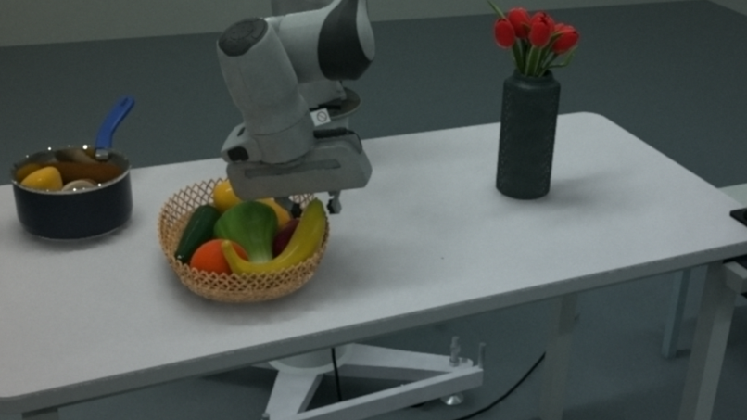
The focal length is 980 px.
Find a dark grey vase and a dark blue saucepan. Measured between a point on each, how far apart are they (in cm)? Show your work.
Dark grey vase: pixel (524, 94), depth ~ 157.2 cm
Dark blue saucepan: pixel (84, 223), depth ~ 141.8 cm
Offset across the image ~ 67.6 cm
Depth offset = 157.2 - 141.8 = 15.4 cm
Distance = sqrt(offset across the image**2 + depth offset**2) = sqrt(67.6**2 + 15.4**2) = 69.3 cm
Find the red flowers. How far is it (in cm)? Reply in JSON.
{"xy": [507, 31], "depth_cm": 153.1}
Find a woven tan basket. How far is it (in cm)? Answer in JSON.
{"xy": [241, 296], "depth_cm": 128.8}
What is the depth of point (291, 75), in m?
1.275
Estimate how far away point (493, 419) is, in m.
2.321
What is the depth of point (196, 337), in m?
1.235
